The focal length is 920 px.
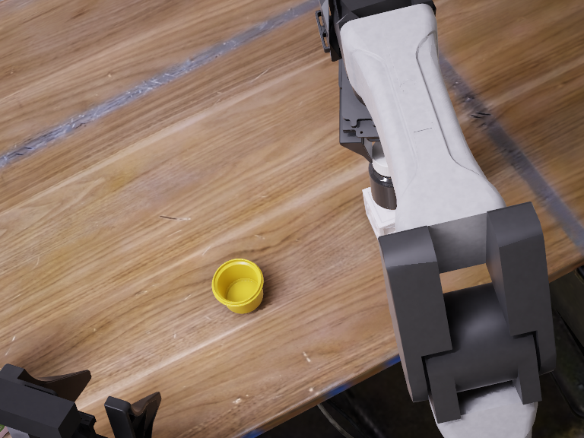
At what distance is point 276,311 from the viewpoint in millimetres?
993

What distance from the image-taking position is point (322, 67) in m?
1.151

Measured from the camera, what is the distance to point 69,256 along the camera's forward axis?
1069 millimetres

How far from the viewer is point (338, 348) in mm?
960

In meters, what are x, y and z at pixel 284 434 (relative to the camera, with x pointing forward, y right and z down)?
(1.821, -0.016, 0.429)

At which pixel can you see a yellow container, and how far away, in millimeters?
(246,290), 1007 millimeters

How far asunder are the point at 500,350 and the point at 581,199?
1.656 feet

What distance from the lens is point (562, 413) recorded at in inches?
69.18

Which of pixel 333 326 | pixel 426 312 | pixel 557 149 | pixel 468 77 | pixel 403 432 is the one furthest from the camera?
pixel 403 432

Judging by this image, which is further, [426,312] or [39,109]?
[39,109]

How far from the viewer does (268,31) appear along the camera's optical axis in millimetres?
1194

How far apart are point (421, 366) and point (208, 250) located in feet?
1.737

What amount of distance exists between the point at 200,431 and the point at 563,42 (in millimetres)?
630

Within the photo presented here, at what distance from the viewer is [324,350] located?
96.2 cm

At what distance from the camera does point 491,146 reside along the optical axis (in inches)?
41.51

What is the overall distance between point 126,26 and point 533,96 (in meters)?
0.545

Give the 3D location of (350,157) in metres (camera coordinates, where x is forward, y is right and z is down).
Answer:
(1.077, 0.068, -0.073)

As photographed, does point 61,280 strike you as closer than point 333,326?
No
